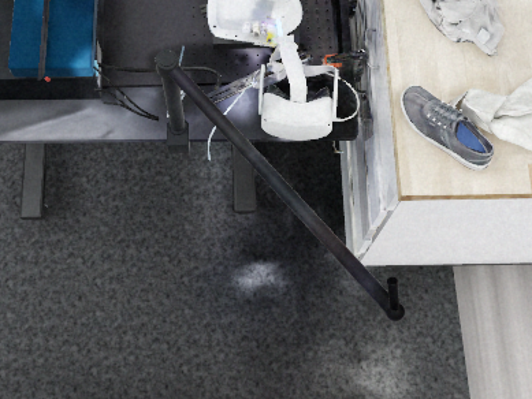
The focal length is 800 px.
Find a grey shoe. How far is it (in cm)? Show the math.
Pixel: (428, 109)
Edge pixels: (400, 95), (492, 158)
Span in pixels = √((492 - 400)² + (158 - 95)²) = 112 px
Physical span ≈ 23.3 cm
Depth = focal length · physical span / span in pixels = 800 · 23.3 / 112 = 166.4 cm
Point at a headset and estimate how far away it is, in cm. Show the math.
Pixel: (308, 116)
Edge pixels: (294, 42), (294, 140)
Span in pixels = 140 - 42 = 98 px
Physical span ≈ 22.1 cm
Depth = focal length · physical span / span in pixels = 800 · 22.1 / 98 = 180.4 cm
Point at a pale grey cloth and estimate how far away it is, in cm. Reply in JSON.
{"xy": [524, 111], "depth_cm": 170.4}
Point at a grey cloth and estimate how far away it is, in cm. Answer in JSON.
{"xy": [460, 6], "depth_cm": 179.0}
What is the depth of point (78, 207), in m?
2.532
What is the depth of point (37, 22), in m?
1.733
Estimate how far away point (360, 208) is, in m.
2.155
